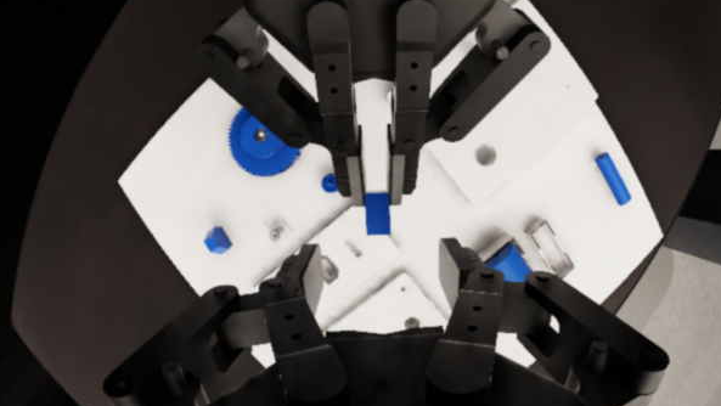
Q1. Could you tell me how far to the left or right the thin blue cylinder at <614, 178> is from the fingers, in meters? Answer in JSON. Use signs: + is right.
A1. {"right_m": 0.205}

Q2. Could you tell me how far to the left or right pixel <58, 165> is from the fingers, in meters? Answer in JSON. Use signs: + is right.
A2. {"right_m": -0.349}

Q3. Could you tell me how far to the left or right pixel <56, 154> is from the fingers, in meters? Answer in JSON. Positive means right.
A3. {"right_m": -0.354}

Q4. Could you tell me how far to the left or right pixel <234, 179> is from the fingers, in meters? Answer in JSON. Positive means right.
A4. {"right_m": -0.116}

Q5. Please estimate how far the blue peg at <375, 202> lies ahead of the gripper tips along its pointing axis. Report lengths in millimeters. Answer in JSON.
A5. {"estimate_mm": 22}

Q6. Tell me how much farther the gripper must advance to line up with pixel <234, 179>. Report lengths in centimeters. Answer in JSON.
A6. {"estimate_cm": 12.1}

